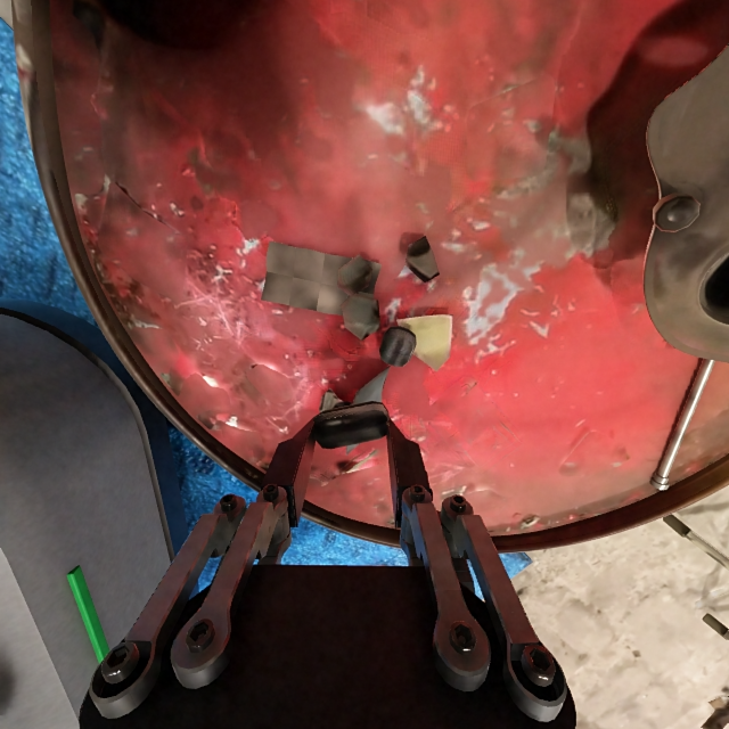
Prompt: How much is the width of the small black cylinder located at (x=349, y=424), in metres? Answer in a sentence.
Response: The breadth of the small black cylinder located at (x=349, y=424) is about 0.021 metres.

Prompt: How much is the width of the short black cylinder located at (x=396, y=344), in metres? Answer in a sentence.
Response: The breadth of the short black cylinder located at (x=396, y=344) is about 0.020 metres.

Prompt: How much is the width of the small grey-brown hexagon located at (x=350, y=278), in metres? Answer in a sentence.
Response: The breadth of the small grey-brown hexagon located at (x=350, y=278) is about 0.022 metres.

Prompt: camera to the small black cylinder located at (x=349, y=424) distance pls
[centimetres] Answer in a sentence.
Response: The camera sees the small black cylinder located at (x=349, y=424) at a depth of 15.9 centimetres.

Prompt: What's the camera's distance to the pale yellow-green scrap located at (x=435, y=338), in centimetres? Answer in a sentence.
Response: Along the camera's viewing axis, the pale yellow-green scrap located at (x=435, y=338) is 20.2 centimetres out.

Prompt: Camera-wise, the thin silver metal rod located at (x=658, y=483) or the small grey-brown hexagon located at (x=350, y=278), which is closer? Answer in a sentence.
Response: Of the thin silver metal rod located at (x=658, y=483) and the small grey-brown hexagon located at (x=350, y=278), the shallower in depth is the small grey-brown hexagon.

